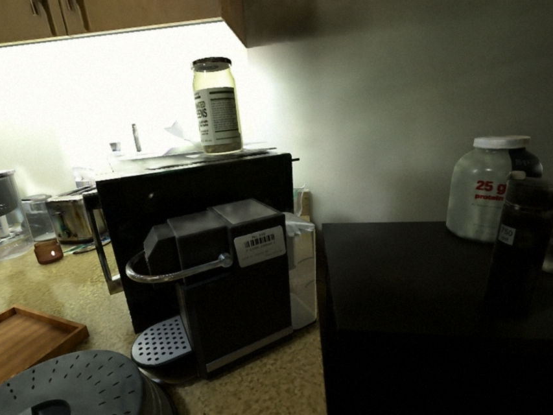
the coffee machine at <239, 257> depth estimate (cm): 37.4
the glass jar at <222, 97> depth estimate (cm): 53.1
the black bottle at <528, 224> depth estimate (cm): 46.1
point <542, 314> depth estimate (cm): 53.0
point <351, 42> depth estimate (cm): 88.4
